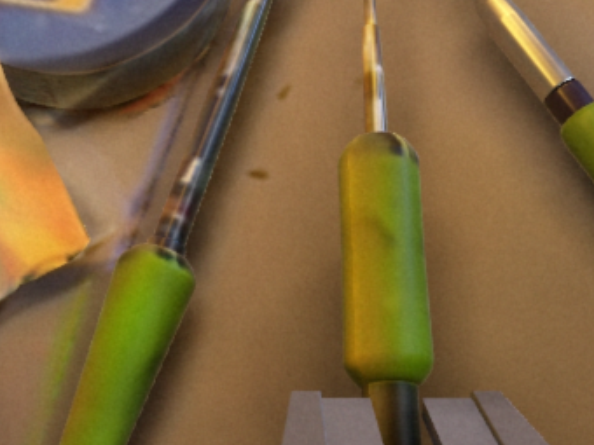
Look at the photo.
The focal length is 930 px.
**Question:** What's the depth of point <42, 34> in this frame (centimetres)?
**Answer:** 18.0 cm.

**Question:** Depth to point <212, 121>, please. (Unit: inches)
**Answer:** 6.8 in.

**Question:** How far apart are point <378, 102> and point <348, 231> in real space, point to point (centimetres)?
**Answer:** 2.6 cm.

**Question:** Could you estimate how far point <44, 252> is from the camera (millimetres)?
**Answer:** 168 mm.

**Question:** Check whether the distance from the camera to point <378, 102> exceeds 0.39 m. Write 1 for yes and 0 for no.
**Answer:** 0

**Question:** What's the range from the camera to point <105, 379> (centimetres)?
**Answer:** 15.2 cm.

